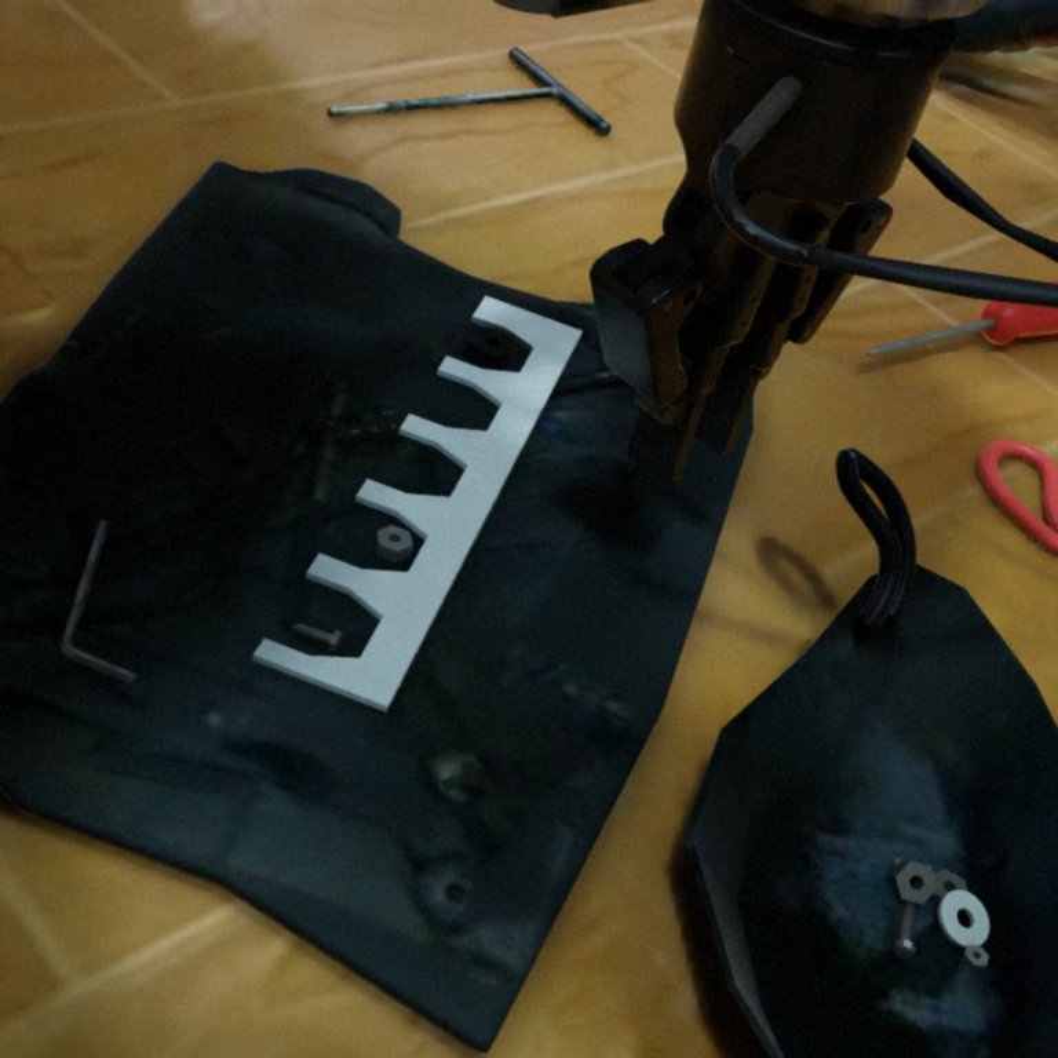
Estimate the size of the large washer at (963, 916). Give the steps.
Actual span ≈ 2.0 cm
Opposite edges: (963, 889), (963, 947)
Span in pixels = 947 - 889 = 58 px
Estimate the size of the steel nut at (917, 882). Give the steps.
Actual span ≈ 1.7 cm
Opposite edges: (888, 874), (937, 888)
Span in pixels = √((937 - 888)² + (888 - 874)²) = 51 px
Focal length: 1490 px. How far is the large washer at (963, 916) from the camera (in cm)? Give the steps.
Depth = focal length · actual span / span in pixels = 1490 · 2.0 / 58 = 51.4 cm
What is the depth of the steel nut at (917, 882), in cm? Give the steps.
Depth = focal length · actual span / span in pixels = 1490 · 1.7 / 51 = 49.7 cm
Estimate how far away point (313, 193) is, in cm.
75.7
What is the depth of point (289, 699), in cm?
50.4
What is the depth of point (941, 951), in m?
0.497
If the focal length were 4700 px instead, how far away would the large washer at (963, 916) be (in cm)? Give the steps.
Depth = focal length · actual span / span in pixels = 4700 · 2.0 / 58 = 162.1 cm
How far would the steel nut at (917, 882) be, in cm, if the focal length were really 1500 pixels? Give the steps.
Depth = focal length · actual span / span in pixels = 1500 · 1.7 / 51 = 50.0 cm
